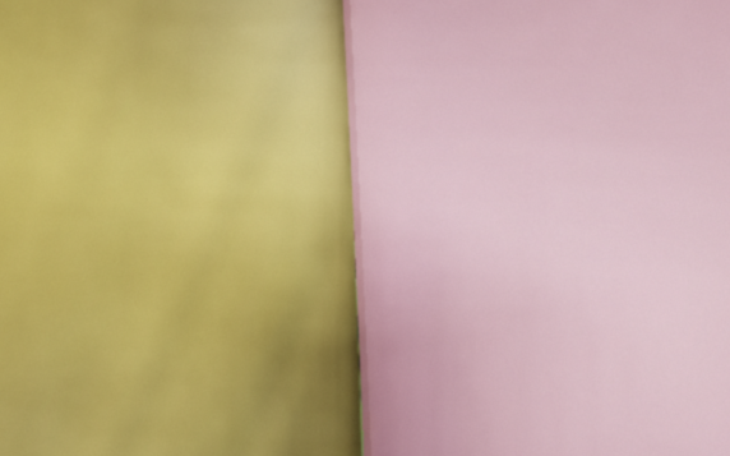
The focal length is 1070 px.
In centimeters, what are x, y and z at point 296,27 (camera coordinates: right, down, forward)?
(-0.8, -2.4, 12.9)

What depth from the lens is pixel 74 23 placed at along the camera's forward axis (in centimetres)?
13.0

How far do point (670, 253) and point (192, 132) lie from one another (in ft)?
0.193

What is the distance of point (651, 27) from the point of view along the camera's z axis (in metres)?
0.123

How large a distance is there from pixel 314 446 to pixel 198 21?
54 millimetres

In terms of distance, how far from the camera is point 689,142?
0.403ft

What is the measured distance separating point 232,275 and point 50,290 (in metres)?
0.023

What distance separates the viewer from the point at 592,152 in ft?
0.406

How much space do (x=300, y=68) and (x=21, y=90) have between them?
0.113ft

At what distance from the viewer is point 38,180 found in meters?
0.132

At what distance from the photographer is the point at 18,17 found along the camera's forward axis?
13.1 centimetres

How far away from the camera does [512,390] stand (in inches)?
4.94

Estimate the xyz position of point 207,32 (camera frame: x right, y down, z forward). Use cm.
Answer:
(-1.9, -2.4, 12.9)

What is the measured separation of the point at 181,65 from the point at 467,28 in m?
0.035

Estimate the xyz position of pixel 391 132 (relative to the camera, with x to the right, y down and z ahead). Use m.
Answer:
(0.003, -0.011, 0.125)

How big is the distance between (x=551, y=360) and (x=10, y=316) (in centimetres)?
6.6

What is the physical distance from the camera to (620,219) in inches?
4.88

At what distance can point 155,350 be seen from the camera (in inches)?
5.18
